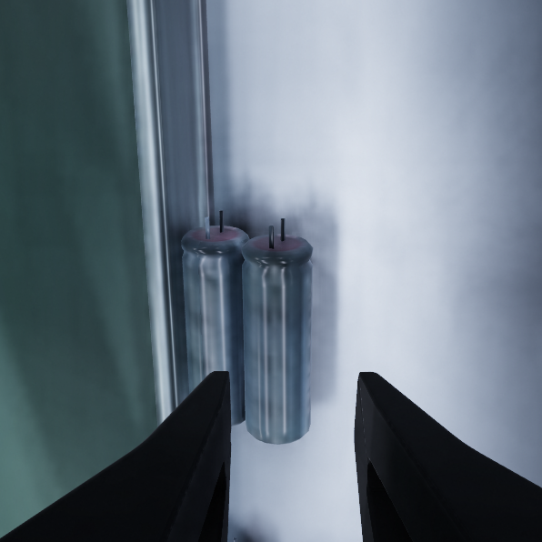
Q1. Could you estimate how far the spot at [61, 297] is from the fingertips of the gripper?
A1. approximately 8.3 cm

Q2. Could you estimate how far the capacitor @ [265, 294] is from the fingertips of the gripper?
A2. approximately 2.3 cm

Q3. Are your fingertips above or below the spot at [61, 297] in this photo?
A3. below

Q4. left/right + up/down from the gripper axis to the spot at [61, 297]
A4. left by 5.6 cm, down by 1.4 cm

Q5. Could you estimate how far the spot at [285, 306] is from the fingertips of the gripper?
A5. approximately 2.1 cm

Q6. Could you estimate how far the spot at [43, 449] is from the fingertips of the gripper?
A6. approximately 11.0 cm

